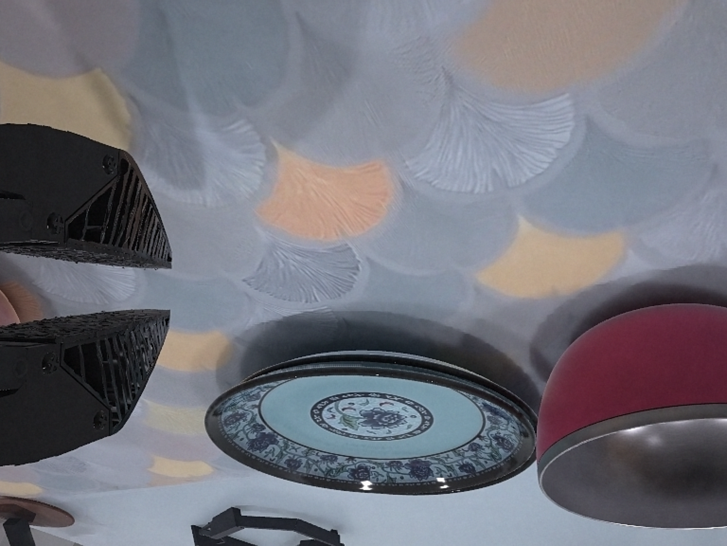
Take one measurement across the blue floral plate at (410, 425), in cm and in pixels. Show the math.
Real span ≈ 17.5 cm
Opposite edges: (204, 417), (535, 437)
Span in pixels = √((535 - 204)² + (437 - 417)²) = 332 px
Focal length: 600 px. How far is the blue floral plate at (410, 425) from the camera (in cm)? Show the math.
Depth = focal length × real span / span in pixels = 600 × 17.5 / 332 = 31.6 cm
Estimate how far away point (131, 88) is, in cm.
19.6
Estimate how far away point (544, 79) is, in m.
0.181
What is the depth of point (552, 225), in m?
0.229
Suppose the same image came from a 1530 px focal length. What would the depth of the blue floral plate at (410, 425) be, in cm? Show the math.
Depth = focal length × real span / span in pixels = 1530 × 17.5 / 332 = 80.6 cm
